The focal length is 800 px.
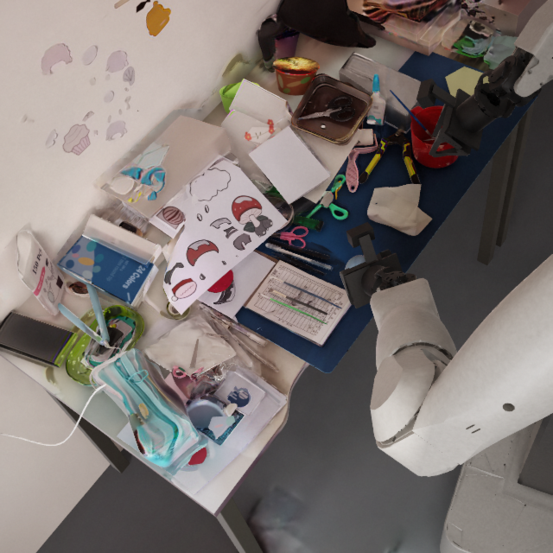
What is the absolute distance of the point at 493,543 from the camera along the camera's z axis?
174.2cm

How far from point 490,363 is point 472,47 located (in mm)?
1251

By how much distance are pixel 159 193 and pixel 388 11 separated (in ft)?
2.375

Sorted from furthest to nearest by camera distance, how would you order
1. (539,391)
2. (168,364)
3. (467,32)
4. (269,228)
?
(467,32), (269,228), (168,364), (539,391)

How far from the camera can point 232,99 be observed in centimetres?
178.5

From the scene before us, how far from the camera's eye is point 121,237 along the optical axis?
161.2 cm

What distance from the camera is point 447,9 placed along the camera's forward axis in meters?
1.876

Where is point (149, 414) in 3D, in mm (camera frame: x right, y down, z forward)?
(-218, 235, 1363)

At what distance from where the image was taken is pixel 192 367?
1436 mm

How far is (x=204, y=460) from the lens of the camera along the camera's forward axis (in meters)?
1.393

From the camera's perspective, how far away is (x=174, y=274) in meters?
1.533

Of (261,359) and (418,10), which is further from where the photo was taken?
(418,10)

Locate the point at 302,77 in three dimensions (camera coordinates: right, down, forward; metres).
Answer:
(0.057, -0.433, 1.733)

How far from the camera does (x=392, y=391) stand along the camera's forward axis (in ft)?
2.816

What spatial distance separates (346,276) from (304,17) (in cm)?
75.1

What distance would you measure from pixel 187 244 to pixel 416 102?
58.2 cm

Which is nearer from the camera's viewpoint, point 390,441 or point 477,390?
point 477,390
